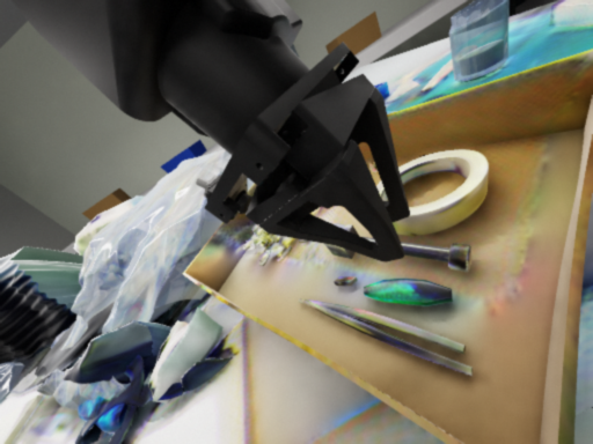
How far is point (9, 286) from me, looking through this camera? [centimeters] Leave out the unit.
47.8

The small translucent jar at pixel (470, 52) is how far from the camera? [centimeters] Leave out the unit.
41.2

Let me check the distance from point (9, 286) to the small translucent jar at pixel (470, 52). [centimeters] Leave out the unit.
107.3

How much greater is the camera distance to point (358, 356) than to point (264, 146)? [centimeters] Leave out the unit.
10.5

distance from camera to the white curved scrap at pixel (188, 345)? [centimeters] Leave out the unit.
23.9

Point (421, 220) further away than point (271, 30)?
yes

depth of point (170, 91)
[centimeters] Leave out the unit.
9.1

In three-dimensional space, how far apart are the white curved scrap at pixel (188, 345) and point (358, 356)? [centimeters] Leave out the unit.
18.5

